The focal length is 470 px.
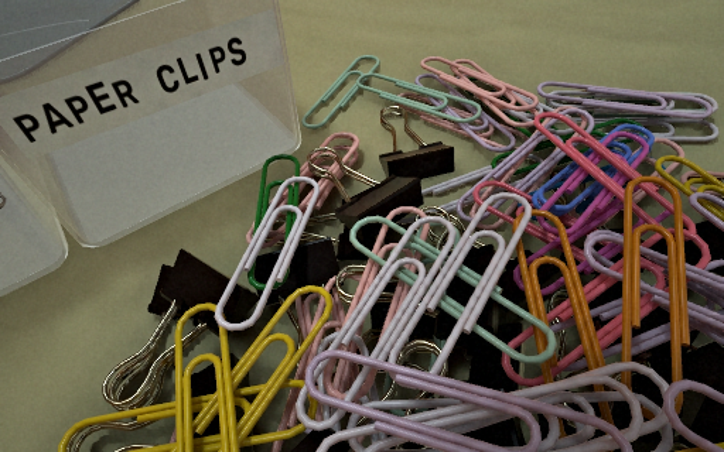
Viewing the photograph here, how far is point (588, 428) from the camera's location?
0.229 feet

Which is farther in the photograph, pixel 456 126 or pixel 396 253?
pixel 456 126

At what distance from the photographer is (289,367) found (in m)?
0.086

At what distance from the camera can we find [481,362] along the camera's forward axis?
95 millimetres

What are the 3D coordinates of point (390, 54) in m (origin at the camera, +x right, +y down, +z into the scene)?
(0.012, -0.069, 0.189)

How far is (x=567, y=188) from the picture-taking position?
0.361 feet

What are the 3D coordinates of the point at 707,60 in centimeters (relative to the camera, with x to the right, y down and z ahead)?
(12.5, -6.0, 16.9)

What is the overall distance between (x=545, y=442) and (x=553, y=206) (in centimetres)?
5.7

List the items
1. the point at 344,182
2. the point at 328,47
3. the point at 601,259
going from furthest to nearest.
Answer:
1. the point at 328,47
2. the point at 344,182
3. the point at 601,259

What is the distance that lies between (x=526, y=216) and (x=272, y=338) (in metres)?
0.057

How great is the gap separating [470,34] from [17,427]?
0.639 feet

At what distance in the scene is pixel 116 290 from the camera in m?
0.120

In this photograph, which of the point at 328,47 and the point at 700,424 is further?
the point at 328,47

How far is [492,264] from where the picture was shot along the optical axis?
0.090 m

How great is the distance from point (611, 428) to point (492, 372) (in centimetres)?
2.8

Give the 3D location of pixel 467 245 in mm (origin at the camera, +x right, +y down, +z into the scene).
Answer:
(21, 4, 94)

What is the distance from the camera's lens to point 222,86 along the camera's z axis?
119 millimetres

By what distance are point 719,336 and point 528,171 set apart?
0.066 meters

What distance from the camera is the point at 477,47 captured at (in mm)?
187

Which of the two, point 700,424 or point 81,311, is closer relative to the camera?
point 700,424

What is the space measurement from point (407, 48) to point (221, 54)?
98 mm

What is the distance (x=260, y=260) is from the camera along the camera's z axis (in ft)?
0.362

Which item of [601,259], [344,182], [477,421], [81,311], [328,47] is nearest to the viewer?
[477,421]
